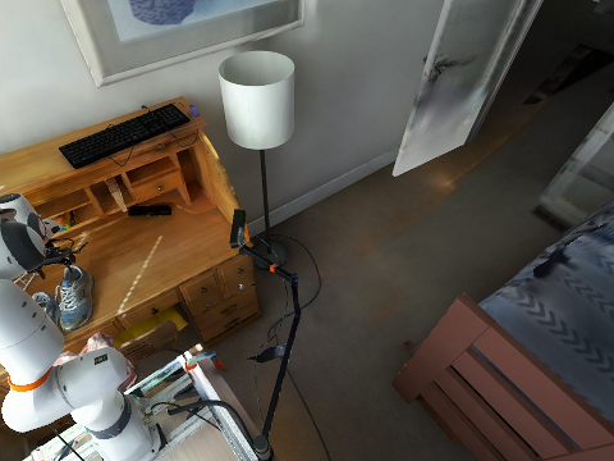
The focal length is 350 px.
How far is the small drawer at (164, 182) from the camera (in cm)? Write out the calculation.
True span ≈ 20.8 cm
Endpoints: (134, 194), (181, 176)
Apparent span = √((181 − 134)² + (194 − 176)²) = 50 px
Distance from the camera = focal length × true span ÷ apparent span = 350 × 20.8 ÷ 50 = 145.6 cm
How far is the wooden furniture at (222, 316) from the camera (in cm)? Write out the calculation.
True span ≈ 34.9 cm
Endpoints: (198, 329), (257, 298)
Apparent span = √((257 − 198)² + (329 − 298)²) = 67 px
Distance from the camera = focal length × true span ÷ apparent span = 350 × 34.9 ÷ 67 = 182.3 cm
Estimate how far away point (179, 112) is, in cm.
139.1
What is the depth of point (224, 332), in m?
2.015
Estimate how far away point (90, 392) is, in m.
0.788
